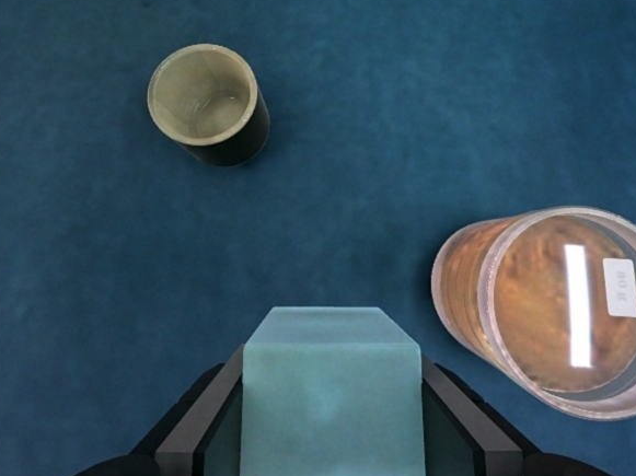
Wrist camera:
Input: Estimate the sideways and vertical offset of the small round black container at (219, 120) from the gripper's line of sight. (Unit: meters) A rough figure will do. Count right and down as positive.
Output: (-0.07, -0.12)
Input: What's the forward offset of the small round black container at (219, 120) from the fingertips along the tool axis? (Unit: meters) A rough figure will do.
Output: 0.07
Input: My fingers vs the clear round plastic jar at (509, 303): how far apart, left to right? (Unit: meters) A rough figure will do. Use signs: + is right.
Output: +0.08
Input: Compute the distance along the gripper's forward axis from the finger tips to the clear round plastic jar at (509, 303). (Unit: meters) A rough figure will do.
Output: 0.03
